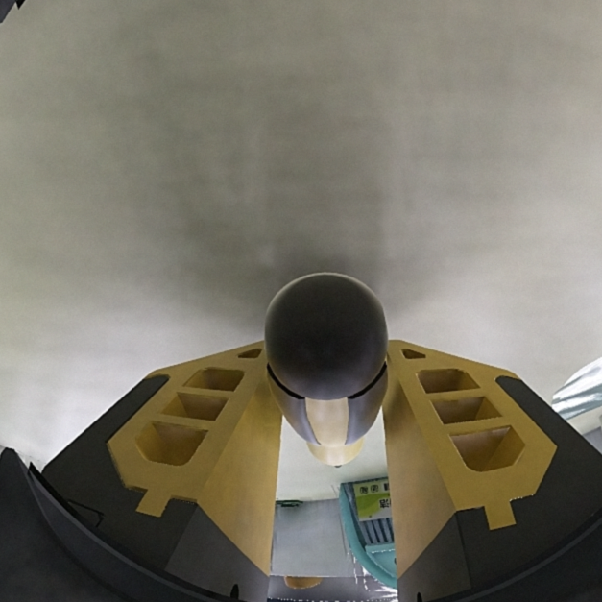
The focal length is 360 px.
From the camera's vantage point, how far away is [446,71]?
45 millimetres

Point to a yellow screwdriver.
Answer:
(317, 393)

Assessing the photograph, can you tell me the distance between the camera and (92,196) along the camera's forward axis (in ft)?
0.211

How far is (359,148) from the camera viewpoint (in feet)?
0.187

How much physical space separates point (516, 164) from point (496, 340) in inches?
2.97

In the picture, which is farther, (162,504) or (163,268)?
(163,268)

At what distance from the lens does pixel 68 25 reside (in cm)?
3.6

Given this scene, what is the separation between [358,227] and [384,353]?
0.087 ft

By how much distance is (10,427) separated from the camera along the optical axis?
0.918ft

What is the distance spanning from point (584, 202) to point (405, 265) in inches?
1.92

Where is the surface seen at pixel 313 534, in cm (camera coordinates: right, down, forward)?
(1.0, 37.6, 49.3)

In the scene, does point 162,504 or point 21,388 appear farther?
point 21,388

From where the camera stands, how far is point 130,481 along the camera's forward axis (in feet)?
0.137

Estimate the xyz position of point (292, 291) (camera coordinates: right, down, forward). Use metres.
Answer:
(-0.001, -0.002, 0.061)

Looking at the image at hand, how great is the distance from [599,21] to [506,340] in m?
0.107

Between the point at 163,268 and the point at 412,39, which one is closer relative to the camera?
the point at 412,39

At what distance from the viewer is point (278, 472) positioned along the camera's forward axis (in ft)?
0.960

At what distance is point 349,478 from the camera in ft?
1.102
